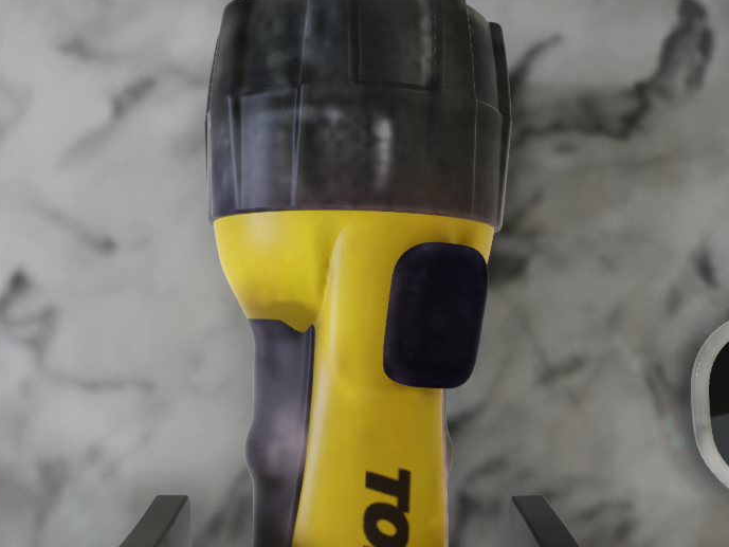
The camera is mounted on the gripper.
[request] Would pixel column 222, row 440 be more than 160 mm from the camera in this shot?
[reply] Yes
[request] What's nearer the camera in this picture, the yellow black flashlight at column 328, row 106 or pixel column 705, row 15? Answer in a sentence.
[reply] The nearer to the camera, of the yellow black flashlight at column 328, row 106 and pixel column 705, row 15, is the yellow black flashlight at column 328, row 106.
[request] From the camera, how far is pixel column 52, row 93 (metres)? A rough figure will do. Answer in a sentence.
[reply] Along the camera's viewing axis, pixel column 52, row 93 is 0.23 m out.
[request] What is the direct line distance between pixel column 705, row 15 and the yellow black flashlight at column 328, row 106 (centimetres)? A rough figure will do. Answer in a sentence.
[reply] Measured in 3D, the distance from pixel column 705, row 15 to the yellow black flashlight at column 328, row 106 is 12 cm.
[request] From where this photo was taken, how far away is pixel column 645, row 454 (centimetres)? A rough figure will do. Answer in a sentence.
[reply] The camera is separated from pixel column 645, row 454 by 21 cm.
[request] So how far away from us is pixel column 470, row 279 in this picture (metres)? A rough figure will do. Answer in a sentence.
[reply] In this image, the depth of pixel column 470, row 279 is roughly 0.17 m.
